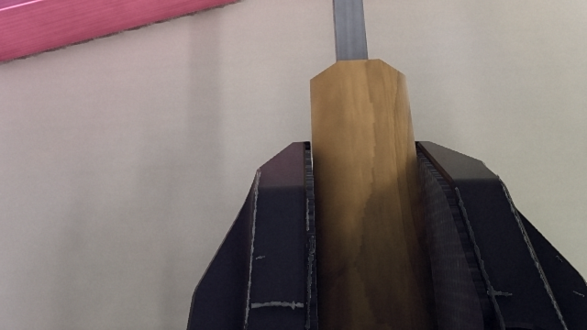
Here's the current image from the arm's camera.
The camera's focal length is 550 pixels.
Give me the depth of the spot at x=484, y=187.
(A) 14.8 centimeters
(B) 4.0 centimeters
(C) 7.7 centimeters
(C) 7.7 centimeters
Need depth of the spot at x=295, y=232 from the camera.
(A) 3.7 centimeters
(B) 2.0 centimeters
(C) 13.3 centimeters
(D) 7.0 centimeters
(D) 7.0 centimeters
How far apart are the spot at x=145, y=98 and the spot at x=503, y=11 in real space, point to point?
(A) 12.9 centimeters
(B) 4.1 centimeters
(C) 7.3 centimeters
(A) 12.9 centimeters
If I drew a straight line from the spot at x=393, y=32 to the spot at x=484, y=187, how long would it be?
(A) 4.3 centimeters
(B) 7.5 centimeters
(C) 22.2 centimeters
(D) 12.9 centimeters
(D) 12.9 centimeters
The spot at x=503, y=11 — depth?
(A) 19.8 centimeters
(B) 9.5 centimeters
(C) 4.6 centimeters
(A) 19.8 centimeters
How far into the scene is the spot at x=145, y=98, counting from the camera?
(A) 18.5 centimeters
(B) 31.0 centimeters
(A) 18.5 centimeters
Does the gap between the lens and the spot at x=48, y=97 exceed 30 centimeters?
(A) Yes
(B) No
(B) No
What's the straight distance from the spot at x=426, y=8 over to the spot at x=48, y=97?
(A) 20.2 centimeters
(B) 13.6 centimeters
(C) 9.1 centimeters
(B) 13.6 centimeters
